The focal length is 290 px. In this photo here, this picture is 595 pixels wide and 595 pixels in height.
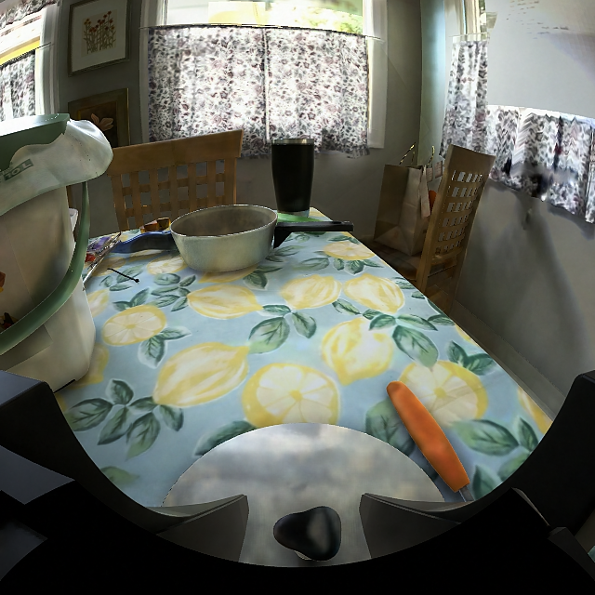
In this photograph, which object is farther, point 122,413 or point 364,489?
point 122,413

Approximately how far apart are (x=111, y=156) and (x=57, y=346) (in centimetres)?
15.6

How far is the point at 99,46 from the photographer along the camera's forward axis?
0.79 meters

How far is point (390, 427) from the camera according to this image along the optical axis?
0.605 feet

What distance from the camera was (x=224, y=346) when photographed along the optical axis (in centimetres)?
25.9

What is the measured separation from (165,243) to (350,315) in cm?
31.9

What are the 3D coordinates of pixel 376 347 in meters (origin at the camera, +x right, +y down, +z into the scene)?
(0.072, 0.045, 0.258)

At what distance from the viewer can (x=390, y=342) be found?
264 mm

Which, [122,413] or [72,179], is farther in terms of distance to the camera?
[122,413]

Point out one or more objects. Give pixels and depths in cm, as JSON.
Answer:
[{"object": "paper bag", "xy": [398, 183], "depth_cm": 116.1}, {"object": "chair", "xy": [138, 163], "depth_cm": 71.7}, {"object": "black tumbler", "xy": [298, 164], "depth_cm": 51.8}, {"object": "saucepan", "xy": [237, 248], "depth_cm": 36.5}, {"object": "bin liner bag", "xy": [25, 169], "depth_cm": 11.0}, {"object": "slotted turner", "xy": [417, 422], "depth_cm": 17.5}]

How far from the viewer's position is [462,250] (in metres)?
1.21

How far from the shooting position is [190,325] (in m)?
0.28

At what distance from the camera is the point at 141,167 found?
0.72 metres

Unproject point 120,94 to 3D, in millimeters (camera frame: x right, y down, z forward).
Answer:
(-815, -934, 955)

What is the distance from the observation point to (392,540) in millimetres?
64

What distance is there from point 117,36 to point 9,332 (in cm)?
154.3

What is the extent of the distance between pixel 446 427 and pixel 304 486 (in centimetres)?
11.6
